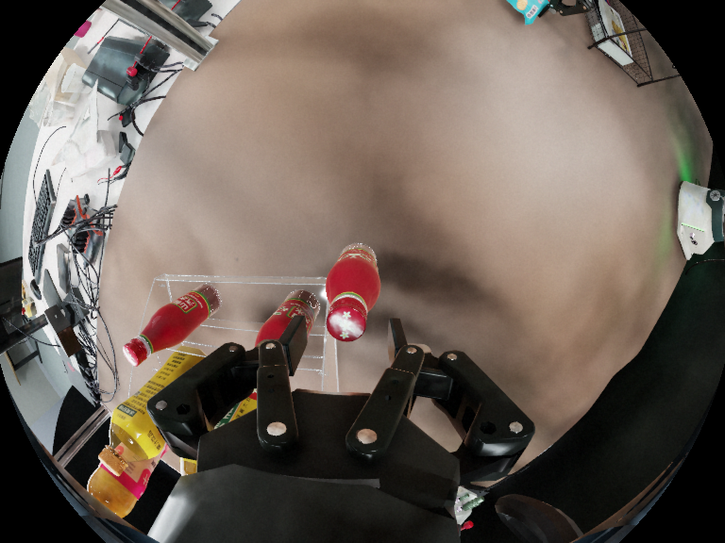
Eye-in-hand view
- the red bottle @ (172,323) lateral position vs fingertips: Left: 22 cm.
- point (433,181) side-to-side offset from the jaws: Right: 10 cm.
- distance, fingertips to point (381,212): 20 cm.
- gripper-frame up/down to the red bottle @ (172,323): Down: 4 cm.
- point (474,226) side-to-side offset from the jaws: Right: 16 cm.
